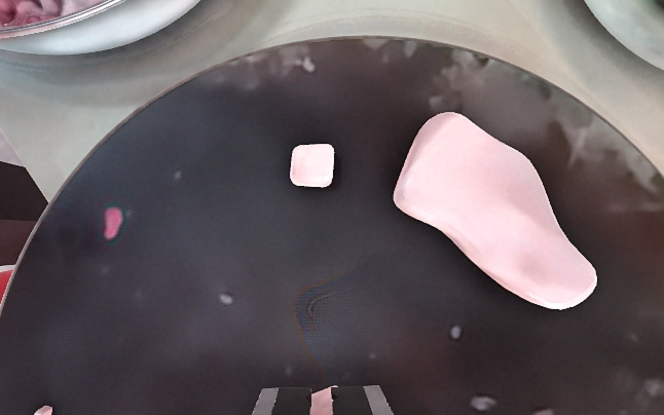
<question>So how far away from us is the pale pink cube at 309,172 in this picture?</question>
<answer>9.8cm</answer>
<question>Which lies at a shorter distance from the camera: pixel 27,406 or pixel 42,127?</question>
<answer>pixel 27,406</answer>
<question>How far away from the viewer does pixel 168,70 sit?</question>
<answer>15.0cm</answer>
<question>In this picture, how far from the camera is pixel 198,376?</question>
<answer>9.6cm</answer>
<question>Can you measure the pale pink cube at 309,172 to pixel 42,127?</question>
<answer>17.3cm</answer>
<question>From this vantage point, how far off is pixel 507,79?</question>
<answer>12.1cm</answer>
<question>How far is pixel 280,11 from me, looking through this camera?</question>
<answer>16.0cm</answer>
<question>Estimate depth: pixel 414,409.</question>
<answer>10.0cm</answer>
